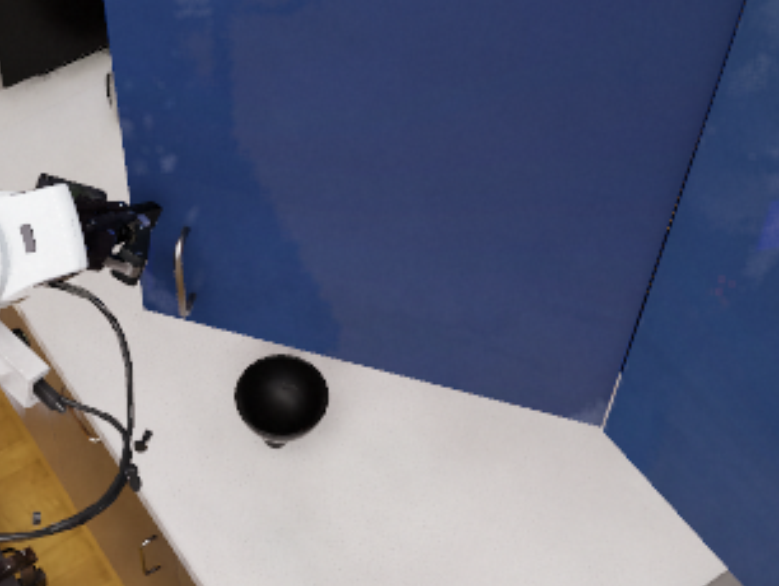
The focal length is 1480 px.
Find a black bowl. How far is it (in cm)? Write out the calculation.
Pixel: (288, 403)
Opposite edges: (249, 365), (313, 429)
Apparent size = √((313 − 249)² + (429 − 365)²) = 91 px
Real size ≈ 12.4 cm
Depth = focal length × real size / apparent size = 1480 × 12.4 / 91 = 201.7 cm
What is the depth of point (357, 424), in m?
1.96
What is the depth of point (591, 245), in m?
1.13
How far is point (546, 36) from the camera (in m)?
0.98
